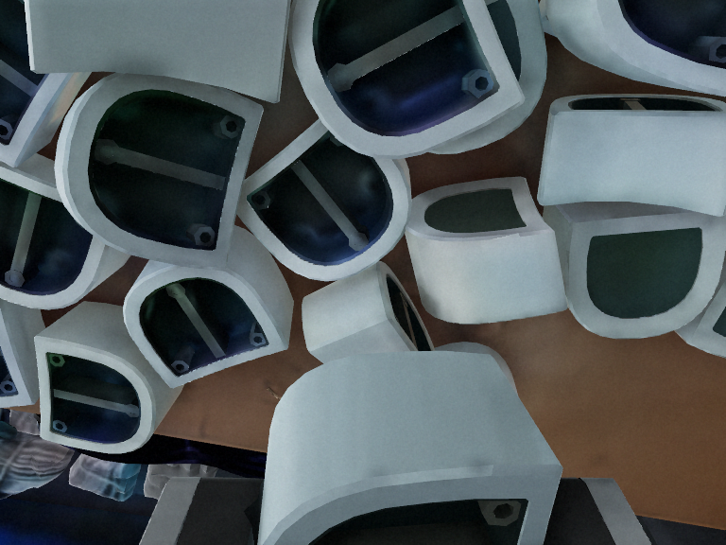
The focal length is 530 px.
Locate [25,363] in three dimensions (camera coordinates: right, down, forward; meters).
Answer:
(-0.115, 0.031, 0.179)

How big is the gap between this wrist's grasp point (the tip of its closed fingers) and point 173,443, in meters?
0.446

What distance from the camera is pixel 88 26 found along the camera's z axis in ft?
0.310

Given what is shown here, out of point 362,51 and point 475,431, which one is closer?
point 475,431

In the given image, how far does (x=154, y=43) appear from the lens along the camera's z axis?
10.0cm

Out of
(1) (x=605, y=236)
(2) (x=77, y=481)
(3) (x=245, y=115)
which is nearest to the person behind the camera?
(3) (x=245, y=115)

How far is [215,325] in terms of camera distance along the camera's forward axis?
17.5cm

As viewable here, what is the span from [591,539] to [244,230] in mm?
141

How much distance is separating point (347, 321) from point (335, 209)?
0.032 m

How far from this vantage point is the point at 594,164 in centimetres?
13.9

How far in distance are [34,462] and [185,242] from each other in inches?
46.83

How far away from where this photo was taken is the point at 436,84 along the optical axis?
0.120m

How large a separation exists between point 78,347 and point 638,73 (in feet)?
0.582

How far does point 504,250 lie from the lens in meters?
0.137

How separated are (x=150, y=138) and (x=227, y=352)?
0.073 metres

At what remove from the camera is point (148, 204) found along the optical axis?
0.140 meters

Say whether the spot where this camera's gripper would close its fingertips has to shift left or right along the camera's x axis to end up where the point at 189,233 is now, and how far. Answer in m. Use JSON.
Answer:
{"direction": "left", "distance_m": 0.051}

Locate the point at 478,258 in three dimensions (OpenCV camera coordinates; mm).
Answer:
(31, -4, 139)

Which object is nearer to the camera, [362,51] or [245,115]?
[362,51]

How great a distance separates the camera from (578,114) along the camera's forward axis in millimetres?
134

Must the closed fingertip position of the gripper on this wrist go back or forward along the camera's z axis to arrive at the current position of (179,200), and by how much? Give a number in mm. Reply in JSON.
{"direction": "forward", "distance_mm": 56}

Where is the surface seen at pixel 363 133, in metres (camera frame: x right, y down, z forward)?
(0.000, -0.030, 0.114)

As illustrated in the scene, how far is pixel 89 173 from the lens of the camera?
0.122 m

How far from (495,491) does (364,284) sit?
0.101 m

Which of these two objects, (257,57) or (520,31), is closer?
(257,57)

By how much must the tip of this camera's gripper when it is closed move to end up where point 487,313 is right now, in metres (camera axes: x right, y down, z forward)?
(0.030, -0.026, 0.060)

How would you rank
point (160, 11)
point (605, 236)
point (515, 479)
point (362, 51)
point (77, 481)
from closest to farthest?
point (515, 479)
point (160, 11)
point (362, 51)
point (605, 236)
point (77, 481)
